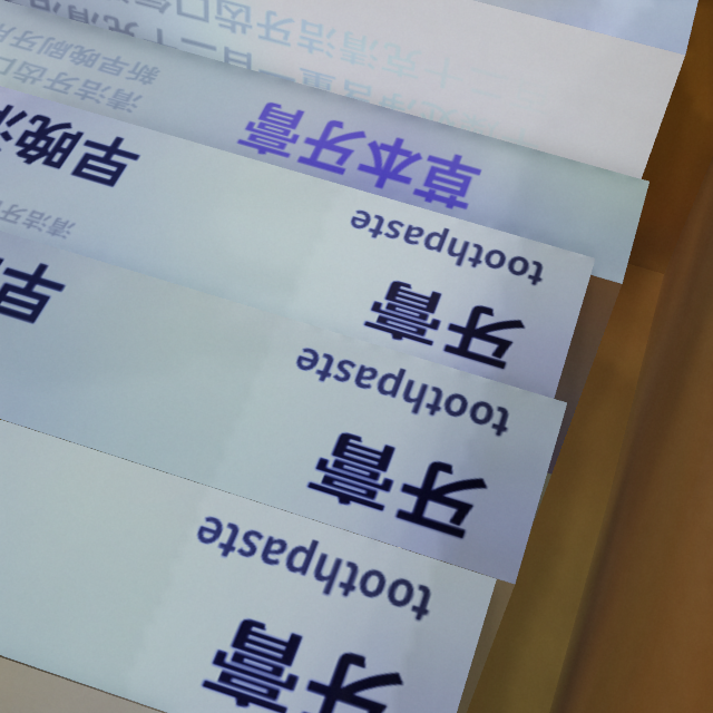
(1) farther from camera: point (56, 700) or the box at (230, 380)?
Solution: box at (230, 380)
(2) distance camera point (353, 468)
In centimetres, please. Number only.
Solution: 28.7
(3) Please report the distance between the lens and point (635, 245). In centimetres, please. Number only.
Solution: 49.8
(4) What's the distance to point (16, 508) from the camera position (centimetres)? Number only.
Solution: 27.4
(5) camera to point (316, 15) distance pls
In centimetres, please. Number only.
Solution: 35.3
